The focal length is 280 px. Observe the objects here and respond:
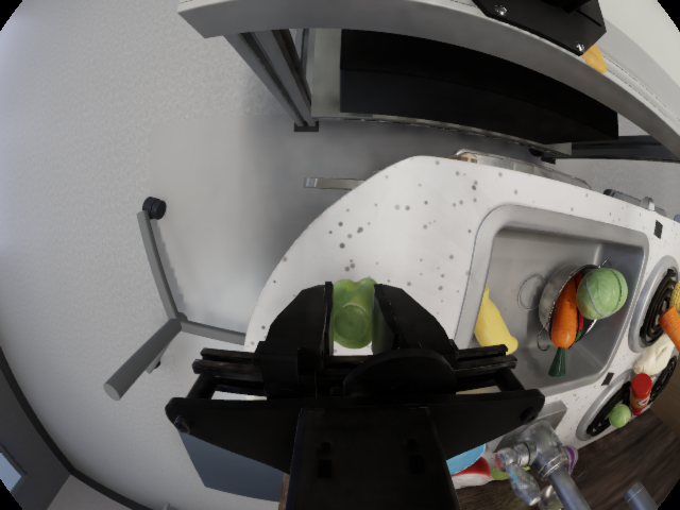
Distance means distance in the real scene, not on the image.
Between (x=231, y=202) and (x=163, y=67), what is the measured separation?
19.75 inches

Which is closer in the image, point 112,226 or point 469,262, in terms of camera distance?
point 469,262

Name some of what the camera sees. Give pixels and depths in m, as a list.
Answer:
- green cabbage [602,288]: 0.185 m
- faucet handle [526,490]: 0.141 m
- silver pan [546,311]: 0.240 m
- tap spout [562,480]: 0.140 m
- orange carrot [563,323]: 0.217 m

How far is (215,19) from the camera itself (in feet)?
0.39

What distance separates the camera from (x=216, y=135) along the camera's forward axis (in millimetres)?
662

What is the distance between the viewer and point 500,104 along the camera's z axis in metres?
0.30

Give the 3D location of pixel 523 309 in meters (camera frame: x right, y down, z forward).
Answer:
(0.204, 0.061, 0.262)

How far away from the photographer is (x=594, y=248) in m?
0.24

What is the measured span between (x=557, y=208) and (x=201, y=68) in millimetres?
866

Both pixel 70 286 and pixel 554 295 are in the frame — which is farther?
pixel 70 286

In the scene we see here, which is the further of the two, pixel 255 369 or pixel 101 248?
pixel 101 248

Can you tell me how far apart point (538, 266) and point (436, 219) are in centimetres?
17.4

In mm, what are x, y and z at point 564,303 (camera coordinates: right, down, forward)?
(237, 51, 227)

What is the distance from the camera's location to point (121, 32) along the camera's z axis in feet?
1.76

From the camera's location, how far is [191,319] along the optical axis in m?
0.81

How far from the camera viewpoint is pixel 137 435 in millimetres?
1015

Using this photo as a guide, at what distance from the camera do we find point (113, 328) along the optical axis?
0.83 meters

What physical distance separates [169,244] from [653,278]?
105.2cm
